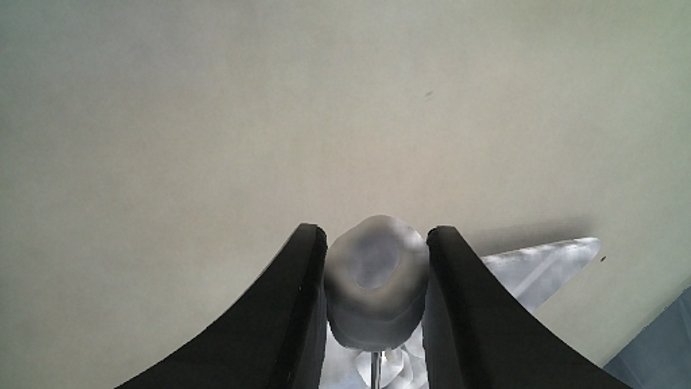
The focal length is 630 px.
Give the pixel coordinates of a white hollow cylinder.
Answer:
[390,288]

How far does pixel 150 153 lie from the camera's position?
165 mm

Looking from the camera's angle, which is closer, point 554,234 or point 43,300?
point 43,300

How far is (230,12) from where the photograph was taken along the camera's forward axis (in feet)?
0.459

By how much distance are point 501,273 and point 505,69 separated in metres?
0.173

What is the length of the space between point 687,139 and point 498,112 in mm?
155

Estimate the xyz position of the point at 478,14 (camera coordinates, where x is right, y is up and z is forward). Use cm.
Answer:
(3.7, 5.0, 17.5)

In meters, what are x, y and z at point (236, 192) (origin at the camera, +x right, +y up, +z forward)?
(-0.034, 0.001, 0.195)

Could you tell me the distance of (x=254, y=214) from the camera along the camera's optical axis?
20.8 cm

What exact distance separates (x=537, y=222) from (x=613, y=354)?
2.010ft

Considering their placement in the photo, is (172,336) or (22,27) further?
(172,336)

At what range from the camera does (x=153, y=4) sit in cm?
13.0

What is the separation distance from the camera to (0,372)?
221mm

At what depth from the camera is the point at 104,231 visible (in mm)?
183

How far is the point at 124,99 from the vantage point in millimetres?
147

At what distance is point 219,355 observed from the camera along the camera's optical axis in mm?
74

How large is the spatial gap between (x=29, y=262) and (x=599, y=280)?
416mm

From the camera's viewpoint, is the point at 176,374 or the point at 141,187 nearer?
the point at 176,374
